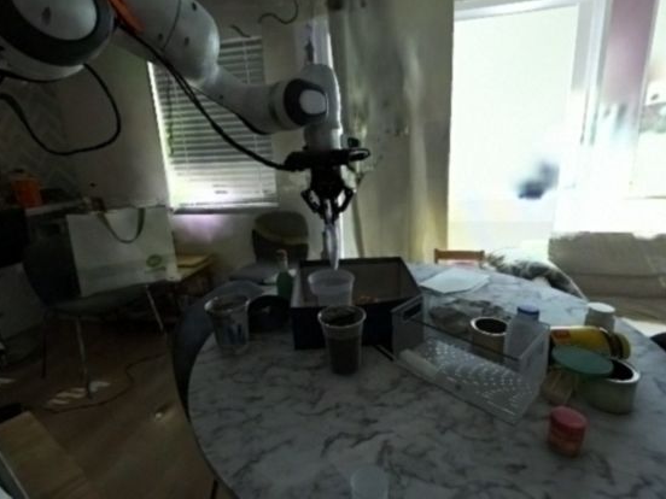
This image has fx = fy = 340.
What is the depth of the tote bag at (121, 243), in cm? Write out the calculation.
True size ≈ 46.1 cm
Opposite edges: (116, 209), (129, 288)
Apparent size = sqrt((129 - 116)^2 + (288 - 209)^2) = 80 px
Distance = focal length * true size / apparent size = 340 * 46.1 / 80 = 195.9 cm
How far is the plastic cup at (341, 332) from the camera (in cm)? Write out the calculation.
True size ≈ 14.2 cm
Opposite edges: (341, 305), (341, 375)
Apparent size = 375 - 305 = 70 px
Distance = focal length * true size / apparent size = 340 * 14.2 / 70 = 69.0 cm
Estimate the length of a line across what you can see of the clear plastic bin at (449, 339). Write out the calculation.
True size ≈ 19.4 cm
Opposite edges: (453, 396), (480, 303)
Apparent size = sqrt((480 - 453)^2 + (396 - 303)^2) = 97 px
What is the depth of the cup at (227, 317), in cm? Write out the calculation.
True size ≈ 14.1 cm
Opposite edges: (227, 295), (227, 356)
Apparent size = 356 - 295 = 61 px
Distance = focal length * true size / apparent size = 340 * 14.1 / 61 = 78.6 cm
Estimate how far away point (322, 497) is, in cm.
46.4
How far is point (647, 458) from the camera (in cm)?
49.3
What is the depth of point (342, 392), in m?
0.660
